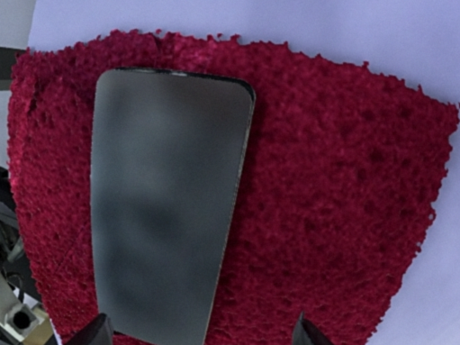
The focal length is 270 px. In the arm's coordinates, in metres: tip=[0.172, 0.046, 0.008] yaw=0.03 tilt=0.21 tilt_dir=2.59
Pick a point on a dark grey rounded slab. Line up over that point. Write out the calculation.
Dark grey rounded slab: at (175, 204)
Where the gripper would land: (223, 260)
Offset right in the image ≈ -0.023 m
Offset up in the image ≈ 0.035 m
Image right, in the arm's axes = (cos(yaw), sin(yaw)) = (cos(0.03), sin(0.03)) = (1.000, 0.030)
Image up, in the arm's axes = (-sin(yaw), cos(yaw)) = (-0.030, 1.000)
Move = offset right × image right + offset up × image up = -0.023 × (1.000, 0.030) + 0.035 × (-0.030, 1.000) = (-0.024, 0.034) m
New position = tip + move = (0.172, 0.046) + (-0.024, 0.034) = (0.148, 0.080) m
Distance to move = √((-0.024)² + 0.034²) = 0.042 m
Lined up before moving (within 0.02 m)? 0.042 ≥ 0.02, so no
